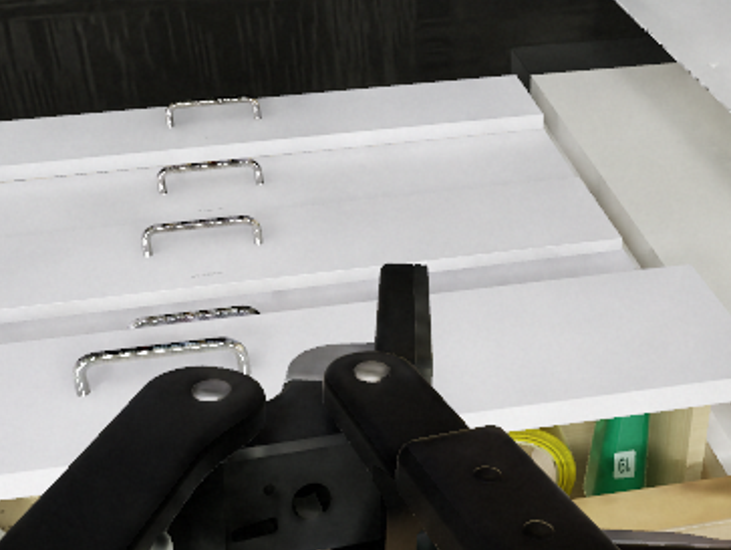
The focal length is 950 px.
nearer the camera, the surface at [75, 228] or the surface at [365, 355]:
surface at [365, 355]
camera depth of the surface at [51, 150] (inches):
43.1
more remote of the surface at [117, 206] and the surface at [208, 502]:
surface at [117, 206]
the surface at [117, 206] / the surface at [27, 115] distance (inches):
15.7
distance camera to the surface at [55, 65] (inches):
50.5
depth at the surface at [27, 115] (inches):
51.9
